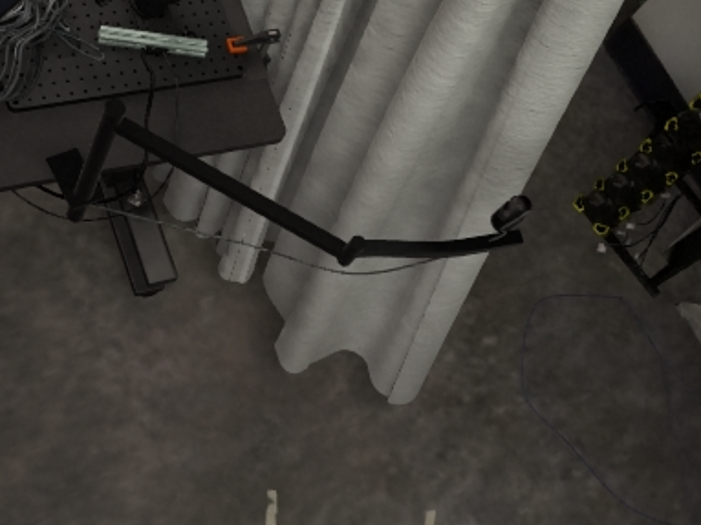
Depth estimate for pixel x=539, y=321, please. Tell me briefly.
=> Pixel x=539, y=321 appears at a camera distance of 11.5 ft.
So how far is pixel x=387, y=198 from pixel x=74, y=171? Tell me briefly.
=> Measured in 3D, the distance from pixel x=387, y=198 to pixel x=74, y=171 is 2.0 ft.
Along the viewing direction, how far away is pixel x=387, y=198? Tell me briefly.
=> Measured from the camera, pixel x=387, y=198 is 8.5 ft away.
